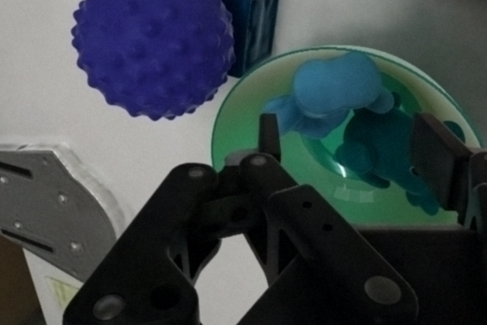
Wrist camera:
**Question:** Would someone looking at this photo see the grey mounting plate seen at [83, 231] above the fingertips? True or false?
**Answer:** False.

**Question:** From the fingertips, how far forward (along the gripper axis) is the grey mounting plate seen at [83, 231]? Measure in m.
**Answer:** Something like 0.210 meters.

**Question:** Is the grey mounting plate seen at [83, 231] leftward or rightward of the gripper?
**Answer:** My answer: left.

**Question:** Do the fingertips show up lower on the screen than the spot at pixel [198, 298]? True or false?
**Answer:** False.

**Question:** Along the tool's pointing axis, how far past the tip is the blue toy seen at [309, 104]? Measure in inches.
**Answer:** 1.3 inches more.

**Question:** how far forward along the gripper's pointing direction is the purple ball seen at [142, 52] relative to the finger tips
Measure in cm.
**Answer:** Around 2.2 centimeters forward.

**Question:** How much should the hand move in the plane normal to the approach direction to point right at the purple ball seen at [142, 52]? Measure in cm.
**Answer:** Shift 8.8 centimeters left and 2.6 centimeters up.

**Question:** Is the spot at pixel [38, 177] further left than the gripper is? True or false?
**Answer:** True

